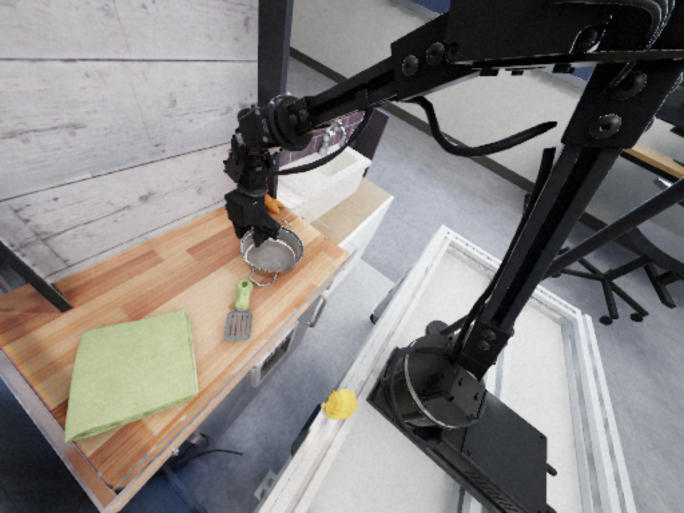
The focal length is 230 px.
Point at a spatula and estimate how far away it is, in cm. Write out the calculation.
Pixel: (243, 305)
Edge pixels: (236, 340), (244, 279)
Span in pixels = √((244 − 236)² + (340 − 279)²) = 62 px
Real span ≈ 8.7 cm
Distance = focal length × real span ÷ span in pixels = 230 × 8.7 ÷ 62 = 32.3 cm
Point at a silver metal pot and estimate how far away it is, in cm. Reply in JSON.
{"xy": [287, 247], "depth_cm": 43.1}
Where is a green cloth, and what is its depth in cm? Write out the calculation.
Pixel: (131, 353)
Edge pixels: (115, 324), (136, 420)
Span in pixels = √((136 − 115)² + (420 − 324)²) = 98 px
Real span ≈ 11.1 cm
Distance = focal length × real span ÷ span in pixels = 230 × 11.1 ÷ 98 = 26.1 cm
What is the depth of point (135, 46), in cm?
22.7
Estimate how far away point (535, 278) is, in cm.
14.7
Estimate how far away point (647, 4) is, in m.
0.06
